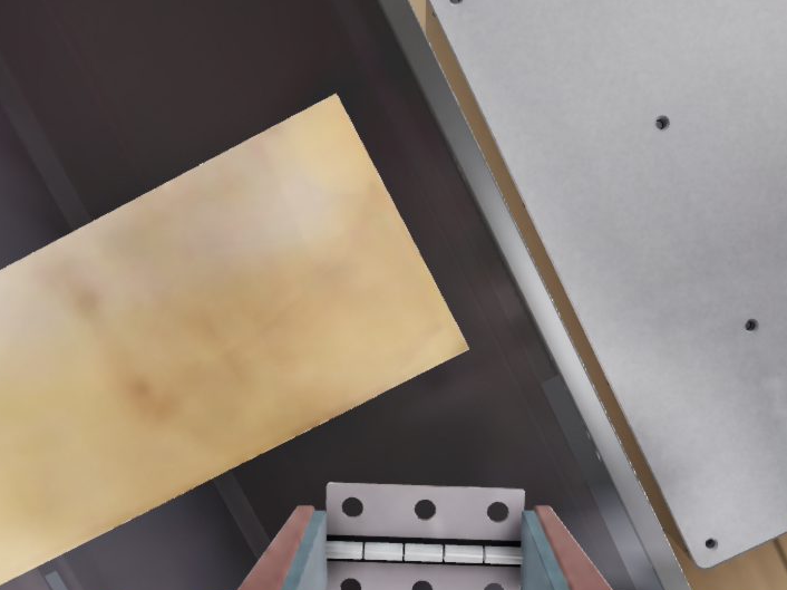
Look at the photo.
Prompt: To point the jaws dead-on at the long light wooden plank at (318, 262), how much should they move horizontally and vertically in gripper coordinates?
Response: 3 centimeters left, 7 centimeters up

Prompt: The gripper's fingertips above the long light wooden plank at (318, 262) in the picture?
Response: no

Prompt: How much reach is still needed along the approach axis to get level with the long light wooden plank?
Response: 3 centimeters

